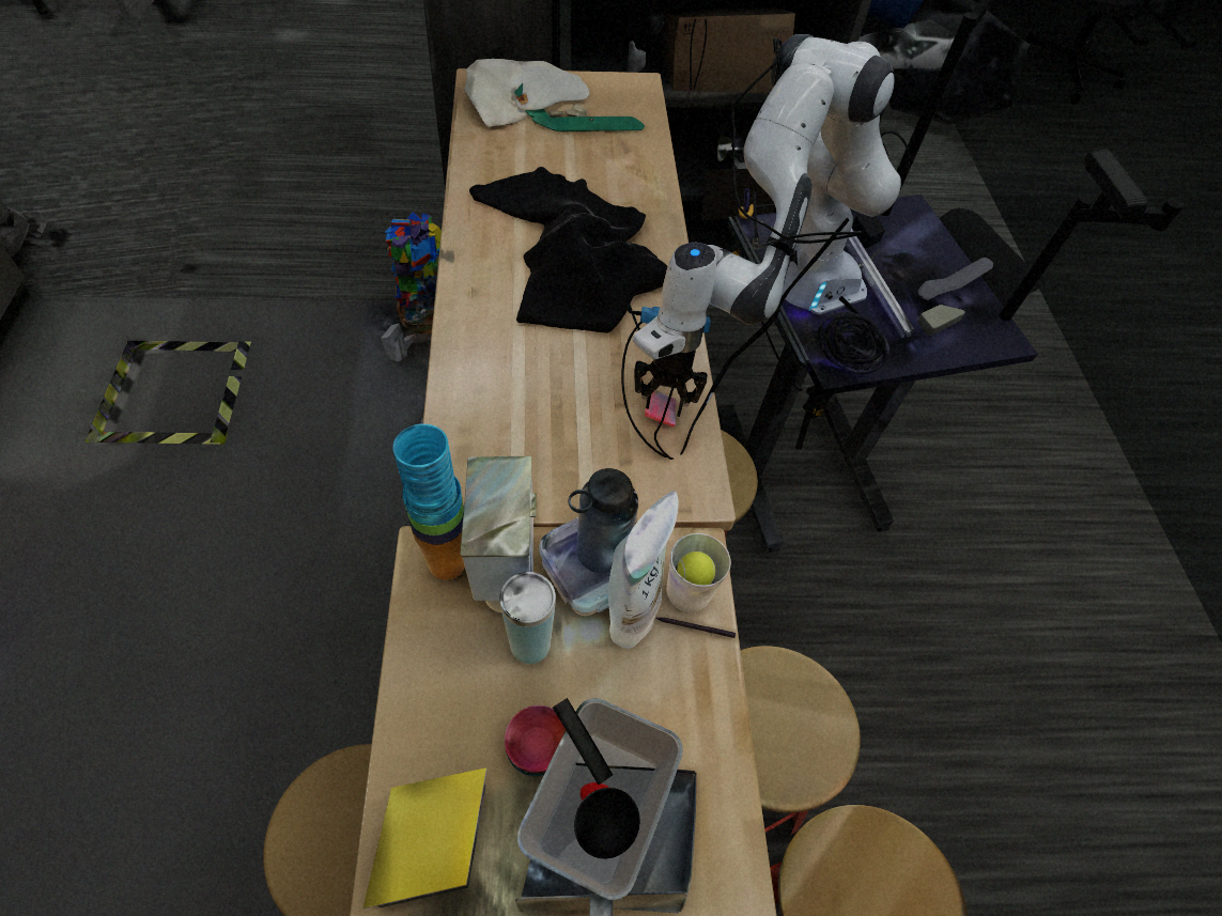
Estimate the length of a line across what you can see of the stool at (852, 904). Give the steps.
Actual size ≈ 33.6 cm
Edge pixels: (779, 904), (966, 904)
Size in the image = 966 - 779 = 187 px
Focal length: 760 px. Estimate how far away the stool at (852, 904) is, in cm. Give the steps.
Depth = focal length · actual size / size in the image = 760 · 33.6 / 187 = 136.6 cm
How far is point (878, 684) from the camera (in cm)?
232.1
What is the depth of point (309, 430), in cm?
276.0
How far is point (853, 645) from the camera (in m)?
2.389
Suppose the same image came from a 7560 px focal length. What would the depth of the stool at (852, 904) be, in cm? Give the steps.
Depth = focal length · actual size / size in the image = 7560 · 33.6 / 187 = 1358.4 cm
